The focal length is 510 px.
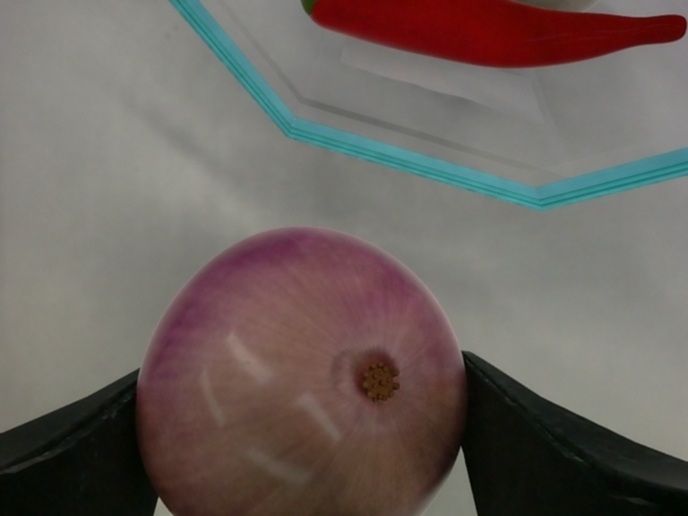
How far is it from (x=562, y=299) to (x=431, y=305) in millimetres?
167

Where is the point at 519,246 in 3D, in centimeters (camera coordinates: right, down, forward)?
(9.3, -0.6, 27.0)

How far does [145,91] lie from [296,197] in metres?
0.112

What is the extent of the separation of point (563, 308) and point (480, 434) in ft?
0.536

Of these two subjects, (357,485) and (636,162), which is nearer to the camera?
(357,485)

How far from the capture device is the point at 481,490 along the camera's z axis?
122 millimetres

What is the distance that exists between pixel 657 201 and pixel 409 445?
24.1 cm

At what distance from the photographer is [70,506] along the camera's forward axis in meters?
0.084

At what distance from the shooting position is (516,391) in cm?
10.8

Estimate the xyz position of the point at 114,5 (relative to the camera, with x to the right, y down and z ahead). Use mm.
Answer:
(-141, -155, 312)

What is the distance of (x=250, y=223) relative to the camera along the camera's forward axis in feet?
0.906

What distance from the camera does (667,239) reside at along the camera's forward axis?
0.270 meters

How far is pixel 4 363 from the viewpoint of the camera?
260 millimetres

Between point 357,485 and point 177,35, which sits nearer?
point 357,485

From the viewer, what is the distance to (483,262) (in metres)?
0.269

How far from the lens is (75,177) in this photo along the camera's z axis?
0.934 ft

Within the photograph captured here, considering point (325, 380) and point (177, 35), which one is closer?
point (325, 380)
